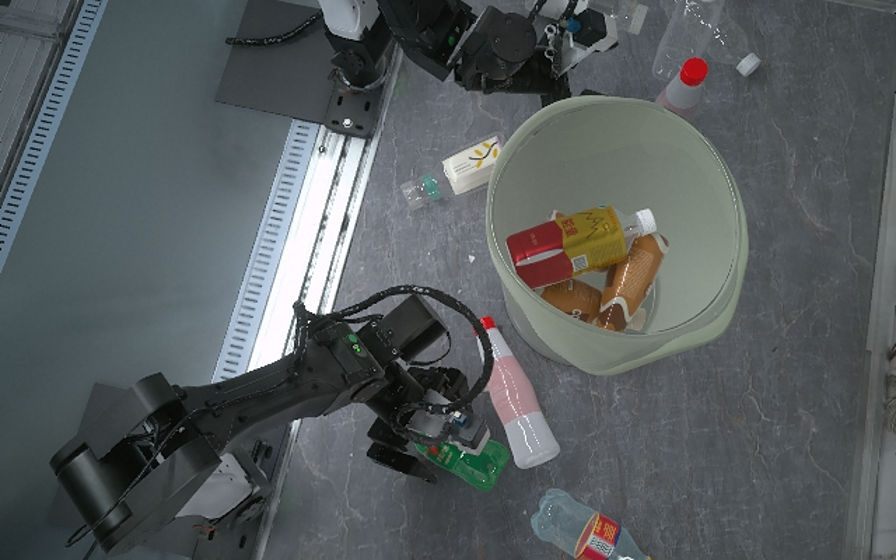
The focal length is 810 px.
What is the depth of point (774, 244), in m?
1.115
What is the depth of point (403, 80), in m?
1.196
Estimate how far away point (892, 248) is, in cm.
112.9
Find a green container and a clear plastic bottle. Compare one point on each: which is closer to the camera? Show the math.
Green container: pixel (619, 135), depth ≈ 92.3 cm
Clear plastic bottle: pixel (454, 181), depth ≈ 109.4 cm
Compare the depths: 92.3 < 109.4
Closer to the camera: green container
